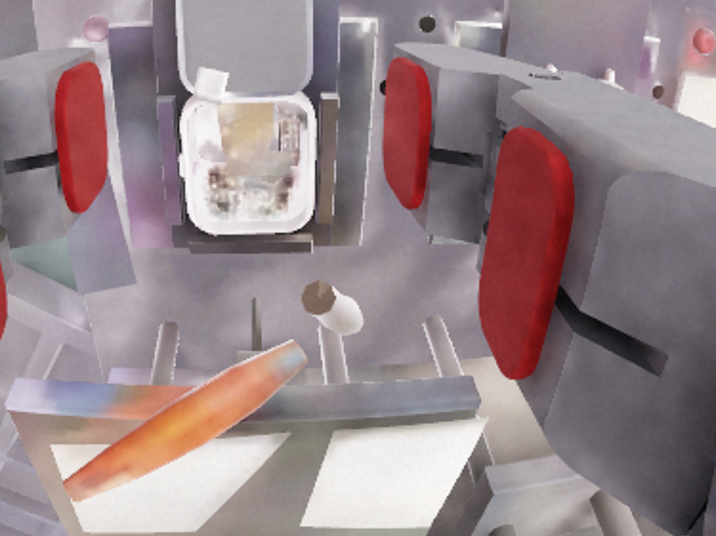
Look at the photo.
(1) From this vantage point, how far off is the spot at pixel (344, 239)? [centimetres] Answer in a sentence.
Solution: The spot at pixel (344, 239) lies at roughly 19.6 centimetres from the camera.
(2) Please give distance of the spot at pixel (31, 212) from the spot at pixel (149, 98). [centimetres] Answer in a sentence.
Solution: The straight-line distance between the spot at pixel (31, 212) and the spot at pixel (149, 98) is 6.8 centimetres.
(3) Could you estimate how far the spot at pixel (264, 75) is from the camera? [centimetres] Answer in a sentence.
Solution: Looking through the camera, the spot at pixel (264, 75) is about 14.3 centimetres away.
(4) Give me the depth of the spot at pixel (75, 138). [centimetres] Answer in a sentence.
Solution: The z-distance from the camera to the spot at pixel (75, 138) is 10.5 centimetres.
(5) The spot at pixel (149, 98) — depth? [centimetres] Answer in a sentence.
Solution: In this image, the depth of the spot at pixel (149, 98) is roughly 15.6 centimetres.
